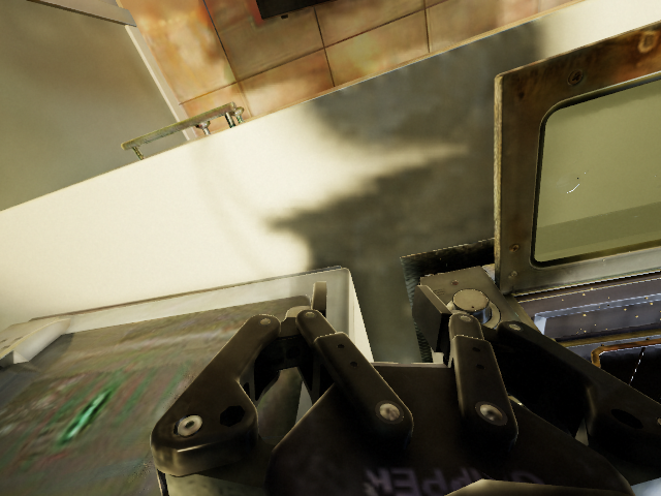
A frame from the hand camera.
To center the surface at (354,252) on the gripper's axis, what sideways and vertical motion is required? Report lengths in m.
It's 0.011 meters right and 0.021 meters down.

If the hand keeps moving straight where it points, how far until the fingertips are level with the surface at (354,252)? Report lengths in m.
That'd be 0.161 meters.

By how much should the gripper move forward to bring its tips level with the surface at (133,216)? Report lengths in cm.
About 16.9 centimeters along the axis.

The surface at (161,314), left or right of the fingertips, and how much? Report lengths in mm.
Best guess: 225 millimeters left.

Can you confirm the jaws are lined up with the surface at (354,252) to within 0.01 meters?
no

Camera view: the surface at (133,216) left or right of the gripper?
I'd say left.

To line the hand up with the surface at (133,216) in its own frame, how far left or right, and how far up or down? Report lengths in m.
Shift 0.254 meters left and 0.024 meters up.

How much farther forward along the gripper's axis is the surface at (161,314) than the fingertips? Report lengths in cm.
Roughly 14.1 centimeters ahead of the tips.

